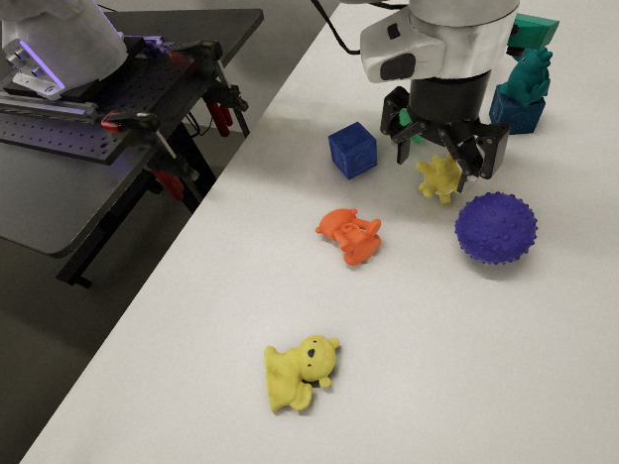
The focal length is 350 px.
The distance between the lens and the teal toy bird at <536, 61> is 46 cm.
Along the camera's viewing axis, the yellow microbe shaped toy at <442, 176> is 46 cm out.
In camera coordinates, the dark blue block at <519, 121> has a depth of 52 cm.
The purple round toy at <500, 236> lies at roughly 37 cm from the camera.
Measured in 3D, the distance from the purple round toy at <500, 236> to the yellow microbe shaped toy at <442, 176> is 12 cm.
